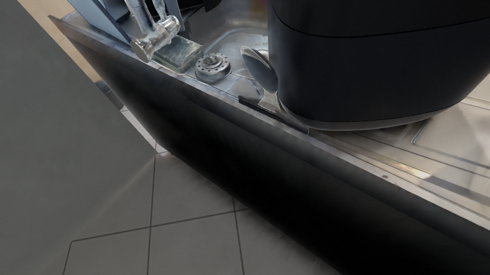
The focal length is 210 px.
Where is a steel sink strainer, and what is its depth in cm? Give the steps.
Position in the image: (211, 67)
Endpoints: (195, 67), (232, 67)
Size in the image = 232 − 195 = 37 px
Physical size ≈ 7.8 cm
Distance from the camera = focal length × physical size / size in the image = 210 × 7.8 / 37 = 44.3 cm
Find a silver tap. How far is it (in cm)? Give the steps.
Position in the image: (157, 40)
Endpoints: (135, 54), (168, 32)
Size in the image = √((168 − 135)² + (54 − 32)²) = 40 px
Physical size ≈ 6.7 cm
Distance from the camera = focal length × physical size / size in the image = 210 × 6.7 / 40 = 35.2 cm
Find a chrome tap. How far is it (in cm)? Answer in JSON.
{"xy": [172, 23], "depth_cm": 35.8}
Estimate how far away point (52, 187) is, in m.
0.961
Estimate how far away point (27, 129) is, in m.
0.788
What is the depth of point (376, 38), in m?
0.197
